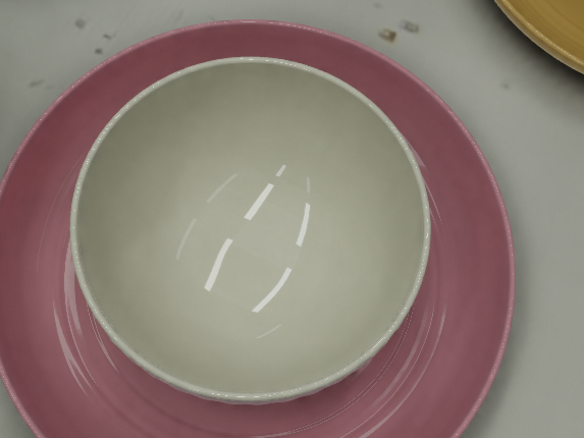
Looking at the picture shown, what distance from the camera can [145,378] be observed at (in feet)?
1.014

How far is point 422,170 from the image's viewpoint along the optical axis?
0.335m

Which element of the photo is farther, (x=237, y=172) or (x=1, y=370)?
(x=237, y=172)

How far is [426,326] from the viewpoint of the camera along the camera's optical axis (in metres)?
0.318

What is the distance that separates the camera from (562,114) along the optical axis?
356 mm

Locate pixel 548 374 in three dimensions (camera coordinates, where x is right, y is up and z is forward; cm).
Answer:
(10.1, -6.1, 32.1)

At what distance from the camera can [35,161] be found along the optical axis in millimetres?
316

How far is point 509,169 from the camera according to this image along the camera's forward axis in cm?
34.7

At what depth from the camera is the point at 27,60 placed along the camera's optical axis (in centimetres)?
35.2

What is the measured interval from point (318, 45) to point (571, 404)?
176mm

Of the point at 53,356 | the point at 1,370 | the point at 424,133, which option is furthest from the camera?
the point at 424,133

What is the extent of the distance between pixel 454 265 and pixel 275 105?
0.096m

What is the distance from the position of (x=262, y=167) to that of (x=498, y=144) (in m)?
0.107

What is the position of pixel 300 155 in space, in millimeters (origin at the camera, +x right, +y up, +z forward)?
(3, 25, 315)

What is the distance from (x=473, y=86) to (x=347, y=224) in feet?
0.318

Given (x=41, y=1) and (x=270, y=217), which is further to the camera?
(x=41, y=1)

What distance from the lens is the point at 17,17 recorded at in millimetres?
358
